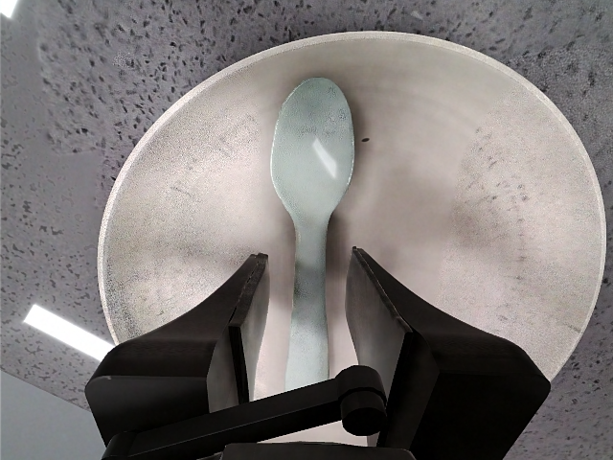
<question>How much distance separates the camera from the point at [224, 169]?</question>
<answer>Roughly 4.9 inches.</answer>
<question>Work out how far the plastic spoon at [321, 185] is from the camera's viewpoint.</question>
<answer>The depth is 5.0 inches.</answer>
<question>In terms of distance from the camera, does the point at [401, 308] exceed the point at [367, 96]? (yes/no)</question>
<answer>no</answer>
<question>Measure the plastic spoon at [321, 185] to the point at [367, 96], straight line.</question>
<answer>That's roughly 1.5 inches.</answer>
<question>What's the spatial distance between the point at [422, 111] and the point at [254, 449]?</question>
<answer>Just about 4.7 inches.</answer>
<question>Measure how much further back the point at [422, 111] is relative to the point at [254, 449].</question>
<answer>3.2 inches.</answer>
